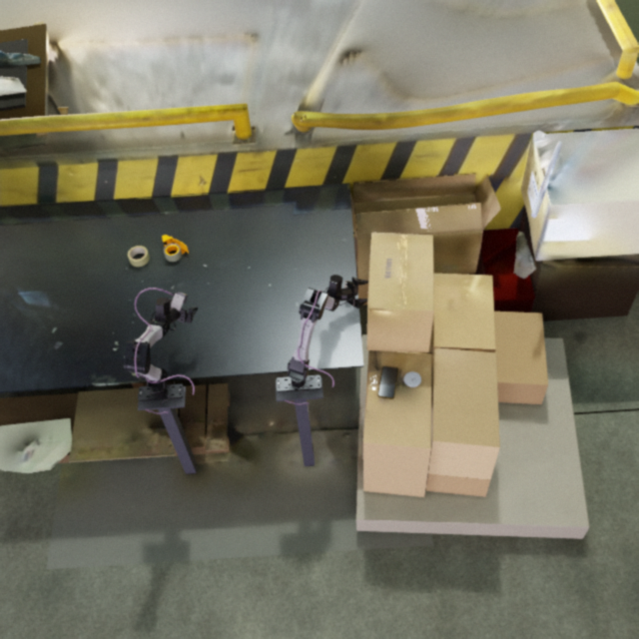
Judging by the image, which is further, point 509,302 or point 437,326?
point 509,302

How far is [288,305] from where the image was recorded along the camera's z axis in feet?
13.010

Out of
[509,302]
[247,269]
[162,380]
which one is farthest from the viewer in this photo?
[509,302]

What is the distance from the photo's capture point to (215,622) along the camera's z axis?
3.836 meters

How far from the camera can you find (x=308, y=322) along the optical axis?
350.7 centimetres

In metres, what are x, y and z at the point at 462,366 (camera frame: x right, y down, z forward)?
(0.661, 0.219, 3.782)

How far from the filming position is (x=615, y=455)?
4.224 metres

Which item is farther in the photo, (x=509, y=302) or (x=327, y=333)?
(x=509, y=302)

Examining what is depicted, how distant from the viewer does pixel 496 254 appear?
4.638 metres

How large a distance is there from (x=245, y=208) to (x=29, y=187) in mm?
1144

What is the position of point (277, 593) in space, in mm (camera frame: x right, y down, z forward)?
(-202, 1303, 3900)

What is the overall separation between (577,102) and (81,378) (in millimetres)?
2769

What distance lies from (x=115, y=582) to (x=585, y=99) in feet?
10.882

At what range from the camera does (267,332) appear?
12.717ft

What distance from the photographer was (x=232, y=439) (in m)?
4.386

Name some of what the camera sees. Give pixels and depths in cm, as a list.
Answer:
- brown carton (404,459): 367.5 cm
- closed carton (410,318): 363.5 cm
- white paper sheet (50,444): 426.4 cm

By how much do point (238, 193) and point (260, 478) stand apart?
1.520 meters

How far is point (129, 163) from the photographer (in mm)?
4231
